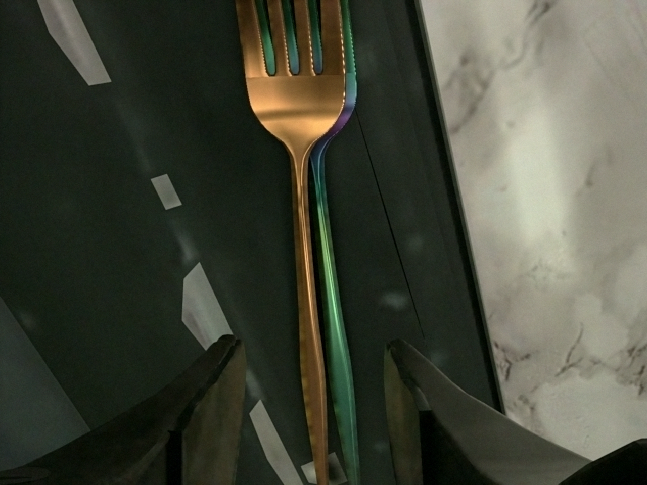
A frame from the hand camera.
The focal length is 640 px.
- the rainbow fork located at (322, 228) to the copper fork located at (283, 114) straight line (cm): 3.3
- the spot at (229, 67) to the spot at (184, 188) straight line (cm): 3.7
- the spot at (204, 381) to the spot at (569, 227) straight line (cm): 12.2
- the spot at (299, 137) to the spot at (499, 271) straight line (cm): 7.5
